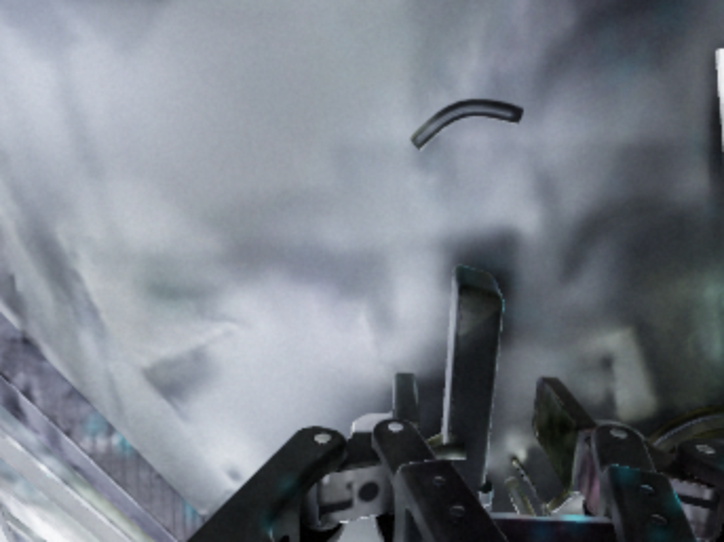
Depth to the black bar at (475, 412), please. Measure in millimetres.
186 mm.
Depth reading at the point at (100, 420)? Measure in millimetres.
Its depth is about 228 mm.
Please tell me the depth of the point at (93, 368) as seen from the camera. Measure in millimetres.
It's 219 mm away.
